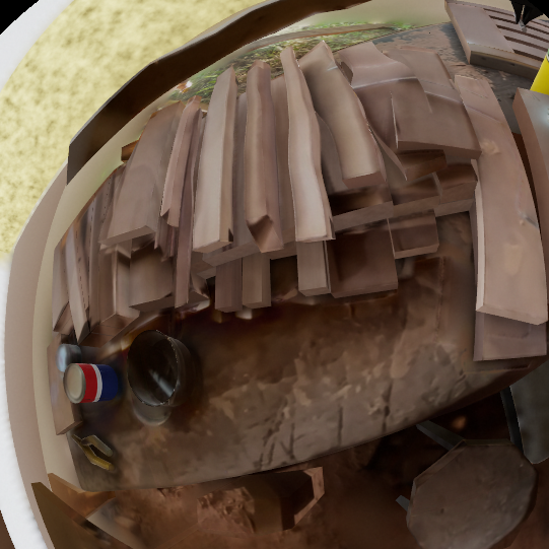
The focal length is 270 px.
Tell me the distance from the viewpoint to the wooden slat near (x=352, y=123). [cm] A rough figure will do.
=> 25 cm
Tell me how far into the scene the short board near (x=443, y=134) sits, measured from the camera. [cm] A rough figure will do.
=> 20 cm
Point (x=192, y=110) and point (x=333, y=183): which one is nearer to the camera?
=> point (x=333, y=183)
